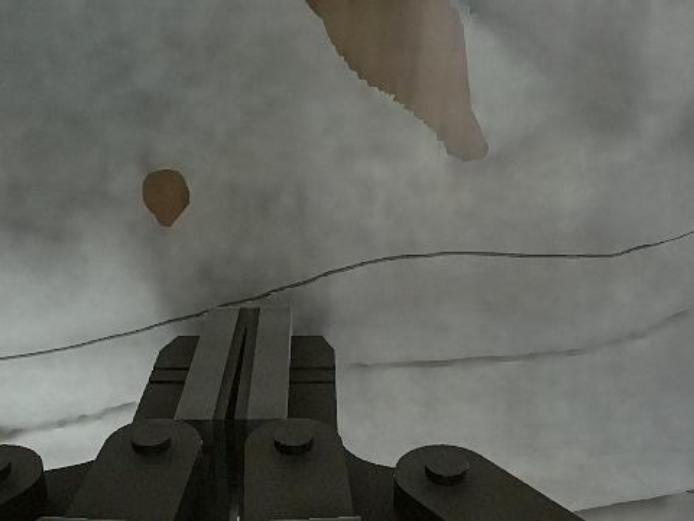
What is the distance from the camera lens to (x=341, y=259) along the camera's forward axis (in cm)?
15.7

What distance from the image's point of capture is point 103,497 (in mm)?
105

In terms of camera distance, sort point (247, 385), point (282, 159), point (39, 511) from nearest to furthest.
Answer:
point (39, 511)
point (247, 385)
point (282, 159)

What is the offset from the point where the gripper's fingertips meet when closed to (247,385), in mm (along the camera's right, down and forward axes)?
(2, -2, -24)

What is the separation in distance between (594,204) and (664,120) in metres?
0.018

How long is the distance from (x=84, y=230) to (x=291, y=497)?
73 mm

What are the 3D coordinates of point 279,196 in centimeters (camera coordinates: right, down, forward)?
(-1.1, -1.1, 15.4)

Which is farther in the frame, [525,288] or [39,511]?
[525,288]

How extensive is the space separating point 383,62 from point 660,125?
1.74 inches

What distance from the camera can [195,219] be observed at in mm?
160

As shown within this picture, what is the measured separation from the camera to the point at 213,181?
6.18 inches

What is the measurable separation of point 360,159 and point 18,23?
56 millimetres

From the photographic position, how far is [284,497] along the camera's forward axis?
0.347 ft

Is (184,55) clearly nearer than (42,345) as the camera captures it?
Yes

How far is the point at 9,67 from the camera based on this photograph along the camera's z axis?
14.3 centimetres

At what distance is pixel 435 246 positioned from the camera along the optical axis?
155 millimetres

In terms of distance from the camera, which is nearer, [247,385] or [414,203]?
[247,385]

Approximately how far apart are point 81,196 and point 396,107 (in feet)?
0.178

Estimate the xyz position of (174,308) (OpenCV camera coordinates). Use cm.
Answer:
(-3.0, 0.8, 16.4)

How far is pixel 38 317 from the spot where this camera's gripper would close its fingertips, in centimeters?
4.1

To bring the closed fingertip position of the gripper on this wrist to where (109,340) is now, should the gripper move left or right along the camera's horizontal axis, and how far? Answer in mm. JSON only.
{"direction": "left", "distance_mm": 26}

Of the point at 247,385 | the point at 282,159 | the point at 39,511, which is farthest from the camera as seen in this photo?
the point at 282,159

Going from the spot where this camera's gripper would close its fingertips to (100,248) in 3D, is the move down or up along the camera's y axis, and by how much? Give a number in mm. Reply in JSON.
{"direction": "up", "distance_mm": 21}

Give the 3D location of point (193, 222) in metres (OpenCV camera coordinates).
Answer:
(-0.026, -0.007, 0.161)

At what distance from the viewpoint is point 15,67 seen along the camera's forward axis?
0.470ft

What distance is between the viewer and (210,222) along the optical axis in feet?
0.525
